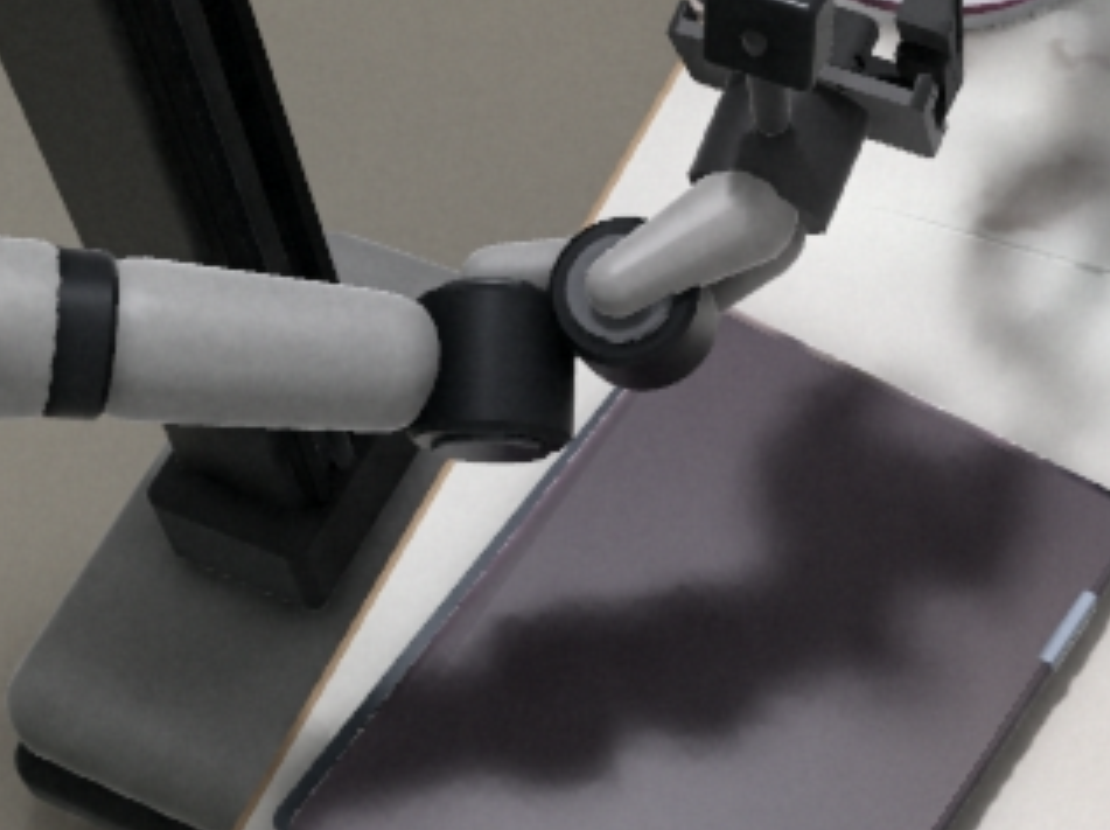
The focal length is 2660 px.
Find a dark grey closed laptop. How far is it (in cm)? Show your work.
Location: (681, 611)
Endpoints: (500, 530), (948, 829)
Span in pixels = √((948 - 500)² + (829 - 530)²) = 539 px
Physical span ≈ 23.8 cm
Depth = focal length × physical span / span in pixels = 2660 × 23.8 / 539 = 117.5 cm
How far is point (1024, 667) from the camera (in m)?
1.11
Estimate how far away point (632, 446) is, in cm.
120.0
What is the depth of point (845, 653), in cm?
112.5
